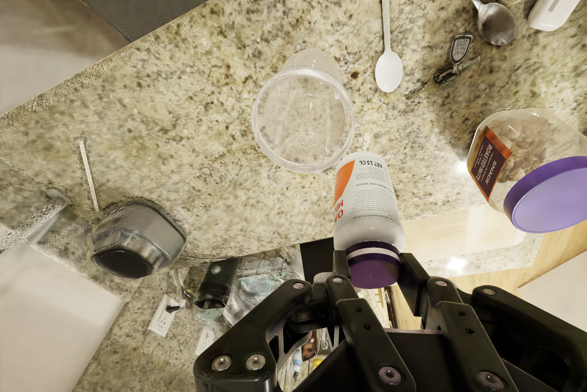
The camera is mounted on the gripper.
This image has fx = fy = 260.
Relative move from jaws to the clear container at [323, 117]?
0.037 m to the left, then 0.110 m up, then 0.247 m forward
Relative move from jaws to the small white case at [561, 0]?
0.244 m to the right, then 0.237 m up, then 0.233 m forward
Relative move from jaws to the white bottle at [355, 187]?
0.009 m to the left, then 0.045 m up, then 0.032 m forward
